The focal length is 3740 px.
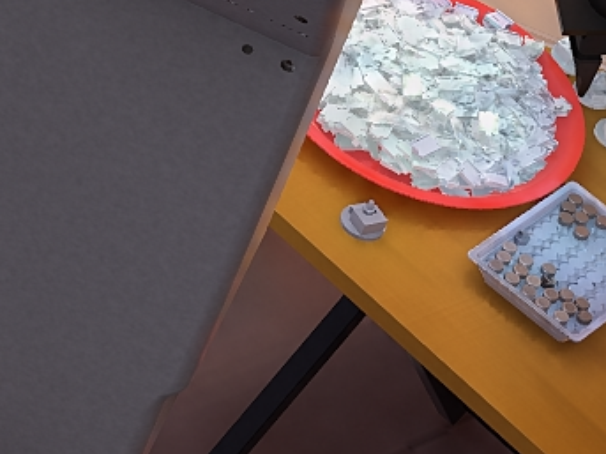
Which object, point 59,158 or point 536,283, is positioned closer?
point 59,158

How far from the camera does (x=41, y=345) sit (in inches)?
83.76

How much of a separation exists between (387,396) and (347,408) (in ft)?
0.149

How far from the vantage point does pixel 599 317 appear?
2.557 metres

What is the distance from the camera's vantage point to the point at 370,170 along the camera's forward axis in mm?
2585

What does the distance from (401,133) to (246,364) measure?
636mm

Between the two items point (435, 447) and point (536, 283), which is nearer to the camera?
point (536, 283)

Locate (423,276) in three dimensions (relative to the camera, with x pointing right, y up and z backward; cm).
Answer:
(8.2, -3.4, -255.7)

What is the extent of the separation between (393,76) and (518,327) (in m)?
0.216

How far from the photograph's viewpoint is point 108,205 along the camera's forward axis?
2051 millimetres

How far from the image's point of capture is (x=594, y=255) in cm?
260.2

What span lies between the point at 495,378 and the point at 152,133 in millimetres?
559

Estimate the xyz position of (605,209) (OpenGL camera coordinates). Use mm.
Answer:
(213, 12, -2632)

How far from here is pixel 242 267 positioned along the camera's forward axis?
2111 mm

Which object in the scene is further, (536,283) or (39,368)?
(536,283)

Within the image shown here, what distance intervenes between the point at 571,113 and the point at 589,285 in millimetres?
170

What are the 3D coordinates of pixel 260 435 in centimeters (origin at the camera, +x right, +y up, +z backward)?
(-3.4, -16.5, -297.0)

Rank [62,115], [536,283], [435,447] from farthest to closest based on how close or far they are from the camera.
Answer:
1. [435,447]
2. [536,283]
3. [62,115]

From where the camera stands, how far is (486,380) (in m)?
2.502

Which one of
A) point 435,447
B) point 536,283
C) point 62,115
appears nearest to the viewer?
point 62,115

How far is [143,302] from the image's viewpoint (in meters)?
2.086

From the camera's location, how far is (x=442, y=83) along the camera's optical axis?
104.37 inches

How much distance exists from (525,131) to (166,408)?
53.4cm
